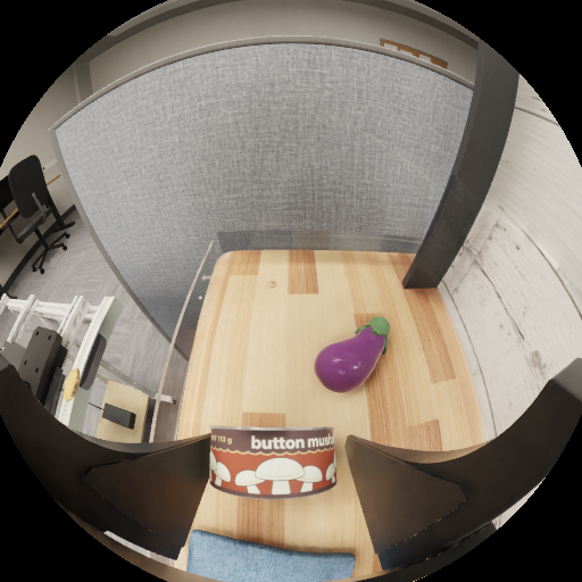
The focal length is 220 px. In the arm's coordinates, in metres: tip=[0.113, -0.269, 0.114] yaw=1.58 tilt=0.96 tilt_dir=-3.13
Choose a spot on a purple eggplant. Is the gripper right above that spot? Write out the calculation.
Purple eggplant: pixel (338, 366)
Going straight down, the gripper lands at: (282, 443)
Offset right in the image ≈ 0.037 m
Offset up in the image ≈ 0.052 m
Image right, in the arm's axes = (cos(yaw), sin(yaw)) = (cos(1.58), sin(1.58)) = (-0.009, 1.000)
Image up, in the arm's axes = (-sin(yaw), cos(yaw)) = (-1.000, -0.009)
Move = offset right × image right + offset up × image up = 0.037 × (-0.009, 1.000) + 0.052 × (-1.000, -0.009) = (-0.052, 0.037) m
Goal = tip + move = (0.113, -0.269) + (-0.052, 0.037) = (0.061, -0.232) m
Length of the move = √((-0.052)² + 0.037²) = 0.064 m
Lined up (within 0.02 m)? 0.064 ≥ 0.02, so no
